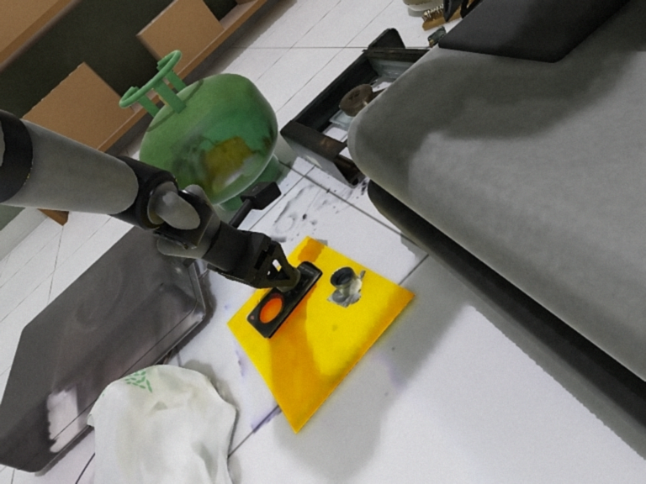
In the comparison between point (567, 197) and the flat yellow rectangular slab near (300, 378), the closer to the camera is point (567, 197).
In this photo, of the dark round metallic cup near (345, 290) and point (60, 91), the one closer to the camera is the dark round metallic cup near (345, 290).
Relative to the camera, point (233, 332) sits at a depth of 66 centimeters.
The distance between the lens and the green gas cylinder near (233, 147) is 79 centimeters.
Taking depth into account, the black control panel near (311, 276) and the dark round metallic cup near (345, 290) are 8 centimeters apart.
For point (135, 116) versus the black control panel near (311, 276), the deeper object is point (135, 116).
